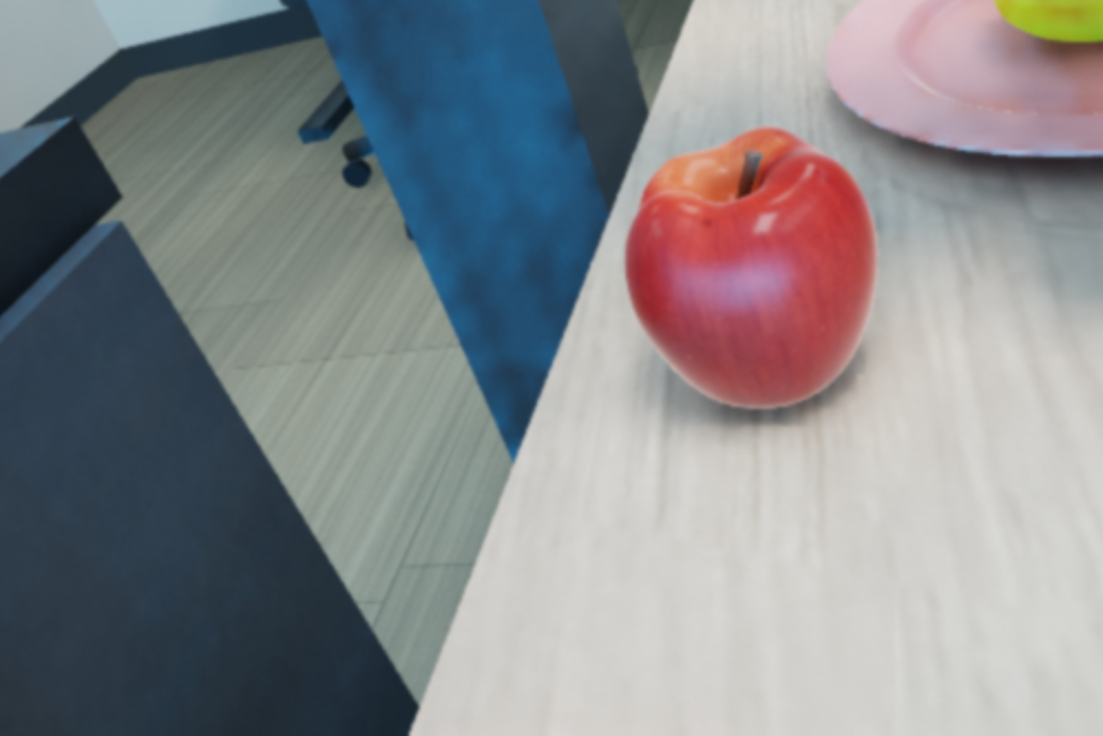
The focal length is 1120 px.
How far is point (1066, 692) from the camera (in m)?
0.244
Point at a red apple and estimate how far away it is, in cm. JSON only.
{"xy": [799, 233], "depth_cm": 30.1}
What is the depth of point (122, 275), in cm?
31.2
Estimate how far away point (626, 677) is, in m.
0.283
